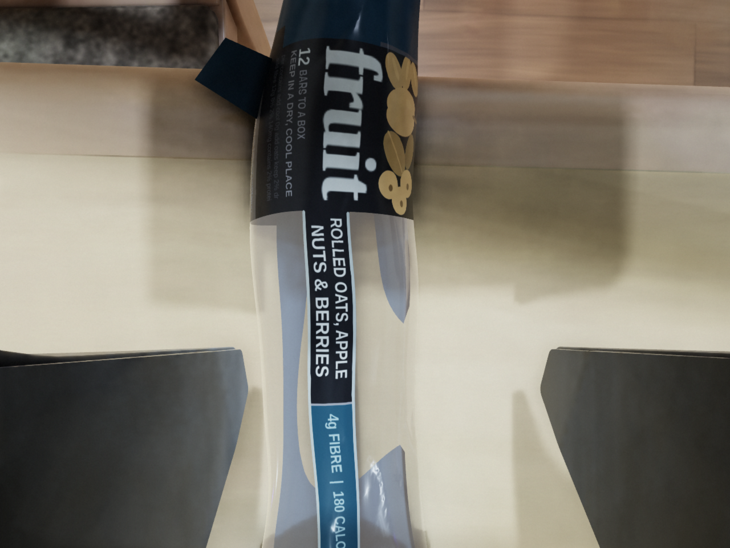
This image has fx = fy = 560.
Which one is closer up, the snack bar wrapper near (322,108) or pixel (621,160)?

the snack bar wrapper near (322,108)

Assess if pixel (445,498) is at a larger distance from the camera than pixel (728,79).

no

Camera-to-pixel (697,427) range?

63 millimetres

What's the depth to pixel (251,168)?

129 millimetres

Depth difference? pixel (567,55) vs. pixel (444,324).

781 millimetres

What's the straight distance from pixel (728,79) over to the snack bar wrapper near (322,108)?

1054 millimetres

